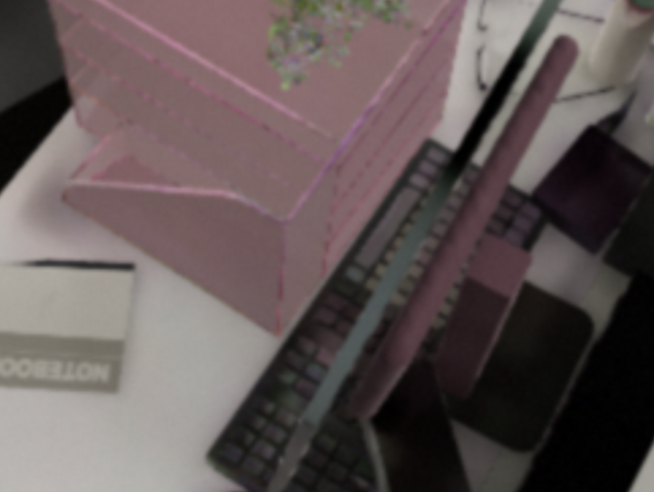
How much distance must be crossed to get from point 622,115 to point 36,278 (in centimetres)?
65.3

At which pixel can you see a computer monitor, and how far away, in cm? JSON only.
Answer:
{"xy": [489, 373], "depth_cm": 126.1}

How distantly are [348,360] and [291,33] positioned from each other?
37.9 cm

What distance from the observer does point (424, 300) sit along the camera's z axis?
94.9 centimetres

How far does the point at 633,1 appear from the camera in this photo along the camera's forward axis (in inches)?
50.67

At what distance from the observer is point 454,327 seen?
1102mm

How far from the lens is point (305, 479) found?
1202 millimetres

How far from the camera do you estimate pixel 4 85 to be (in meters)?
1.978

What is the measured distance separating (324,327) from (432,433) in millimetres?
177

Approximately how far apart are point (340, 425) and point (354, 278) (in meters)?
0.154

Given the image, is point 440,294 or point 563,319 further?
point 563,319

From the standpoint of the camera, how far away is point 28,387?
1.252 m

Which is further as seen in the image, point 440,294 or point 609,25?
point 609,25

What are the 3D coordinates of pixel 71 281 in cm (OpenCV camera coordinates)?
(-25.7, 3.6, 129.7)

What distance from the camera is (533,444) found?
123.2cm

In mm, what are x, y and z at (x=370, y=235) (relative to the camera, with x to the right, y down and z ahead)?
(46, -11, 1317)

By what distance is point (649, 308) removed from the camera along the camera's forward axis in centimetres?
121.1
